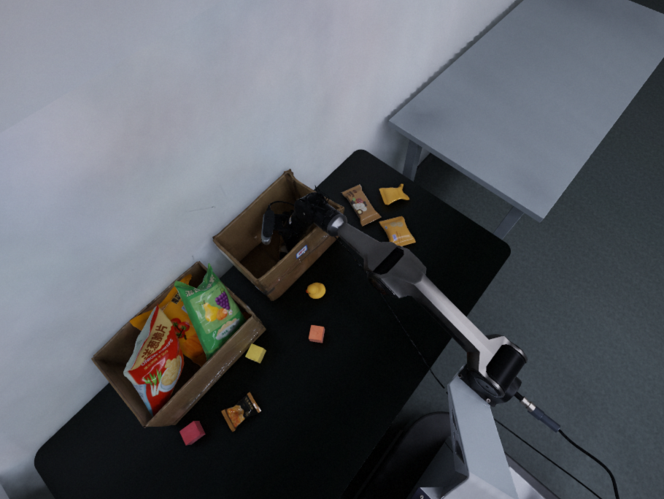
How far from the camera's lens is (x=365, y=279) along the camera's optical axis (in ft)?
3.427

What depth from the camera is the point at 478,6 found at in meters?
1.301

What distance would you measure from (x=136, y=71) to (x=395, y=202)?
79.0cm

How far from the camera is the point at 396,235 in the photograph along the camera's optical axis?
1.069 metres

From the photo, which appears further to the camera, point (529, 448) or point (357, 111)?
point (529, 448)

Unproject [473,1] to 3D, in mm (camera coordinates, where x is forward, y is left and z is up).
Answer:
(1249, -514, 895)

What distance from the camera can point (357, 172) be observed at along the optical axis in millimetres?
1199

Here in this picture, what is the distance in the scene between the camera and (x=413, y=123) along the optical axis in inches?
47.33

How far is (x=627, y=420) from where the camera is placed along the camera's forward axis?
1.467 meters

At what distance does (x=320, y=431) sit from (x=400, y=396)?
20.8 cm

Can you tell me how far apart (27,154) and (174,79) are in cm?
22.6

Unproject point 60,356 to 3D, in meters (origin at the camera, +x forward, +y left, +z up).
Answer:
(0.789, 0.551, -0.215)

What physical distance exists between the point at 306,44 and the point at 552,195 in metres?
0.823

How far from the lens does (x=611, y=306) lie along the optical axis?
1654 mm

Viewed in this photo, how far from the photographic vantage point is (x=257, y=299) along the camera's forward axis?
1.037 m

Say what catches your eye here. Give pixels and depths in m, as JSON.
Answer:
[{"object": "snack bag", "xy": [152, 352], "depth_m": 0.781}, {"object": "brown biscuit packet", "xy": [357, 199], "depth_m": 1.134}]

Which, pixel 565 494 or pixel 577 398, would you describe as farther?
pixel 577 398

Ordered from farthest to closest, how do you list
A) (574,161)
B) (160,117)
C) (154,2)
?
(574,161)
(160,117)
(154,2)
